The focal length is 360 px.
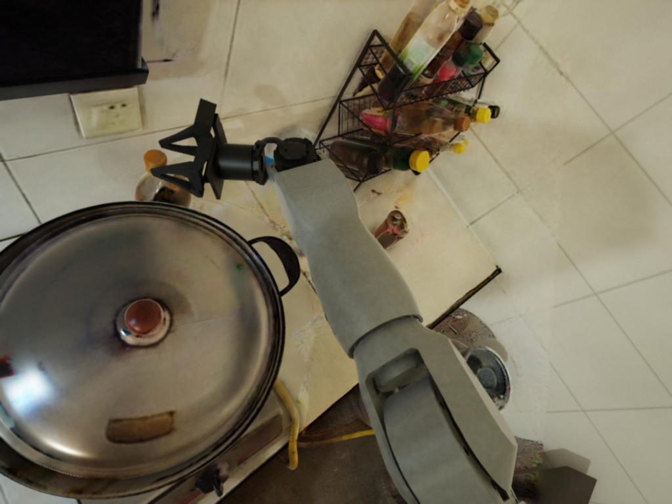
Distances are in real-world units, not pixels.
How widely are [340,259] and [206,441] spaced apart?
0.916 ft

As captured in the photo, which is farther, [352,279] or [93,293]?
[93,293]

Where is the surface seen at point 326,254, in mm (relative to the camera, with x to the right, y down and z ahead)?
(-11, 3, 424)

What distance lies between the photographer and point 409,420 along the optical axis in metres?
0.31

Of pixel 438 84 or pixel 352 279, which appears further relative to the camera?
pixel 438 84

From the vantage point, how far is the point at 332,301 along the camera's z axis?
0.40 meters

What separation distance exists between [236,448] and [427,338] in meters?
0.40

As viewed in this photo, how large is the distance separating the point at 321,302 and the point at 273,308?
14.4 cm

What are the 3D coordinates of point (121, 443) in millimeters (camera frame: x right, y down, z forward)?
(-235, 209, 393)

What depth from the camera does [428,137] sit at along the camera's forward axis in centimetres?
103.4

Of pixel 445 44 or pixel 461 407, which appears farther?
pixel 445 44

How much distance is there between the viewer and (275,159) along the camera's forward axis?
547 mm

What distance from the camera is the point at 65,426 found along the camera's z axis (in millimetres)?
378

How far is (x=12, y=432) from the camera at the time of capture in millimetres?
372

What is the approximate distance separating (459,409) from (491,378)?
36.35 inches

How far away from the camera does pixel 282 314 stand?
533mm

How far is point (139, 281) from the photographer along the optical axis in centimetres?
44.3
